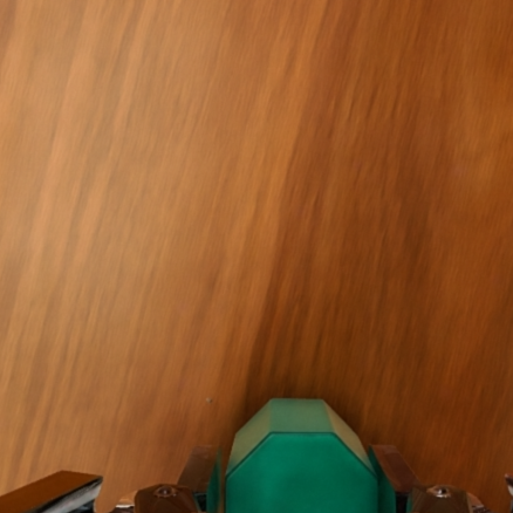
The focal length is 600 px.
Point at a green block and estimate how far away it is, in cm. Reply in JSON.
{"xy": [291, 505], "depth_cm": 14.4}
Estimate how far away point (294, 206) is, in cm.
18.7
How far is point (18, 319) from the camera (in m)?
0.186
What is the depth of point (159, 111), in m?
0.188
